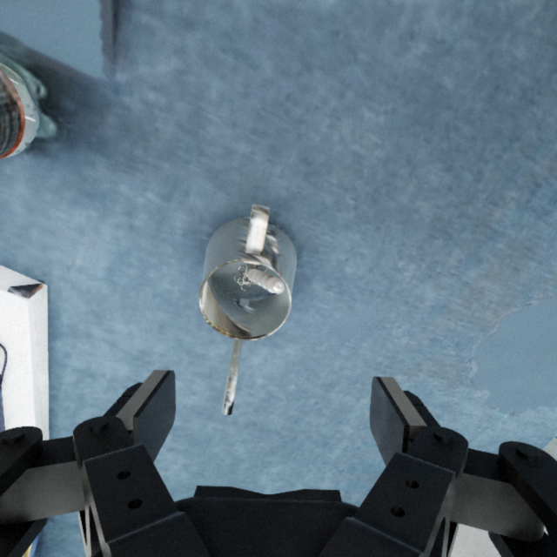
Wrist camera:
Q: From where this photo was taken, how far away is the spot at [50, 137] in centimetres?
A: 28.9
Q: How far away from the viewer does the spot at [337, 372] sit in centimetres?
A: 38.5
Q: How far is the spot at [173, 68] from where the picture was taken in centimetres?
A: 27.0
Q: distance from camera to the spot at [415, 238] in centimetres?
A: 32.5
